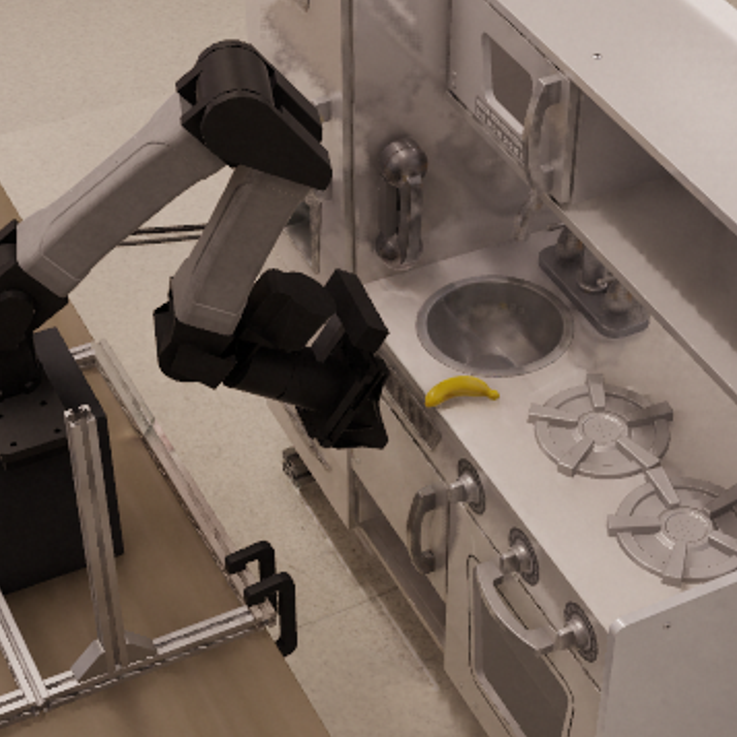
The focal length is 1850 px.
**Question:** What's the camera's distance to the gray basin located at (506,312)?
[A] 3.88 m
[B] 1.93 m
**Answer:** B

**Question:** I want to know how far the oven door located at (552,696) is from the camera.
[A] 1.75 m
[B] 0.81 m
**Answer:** A

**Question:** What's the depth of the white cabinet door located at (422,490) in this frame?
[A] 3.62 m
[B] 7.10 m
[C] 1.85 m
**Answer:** C

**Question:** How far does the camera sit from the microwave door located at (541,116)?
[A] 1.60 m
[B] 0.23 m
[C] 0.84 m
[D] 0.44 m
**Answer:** A

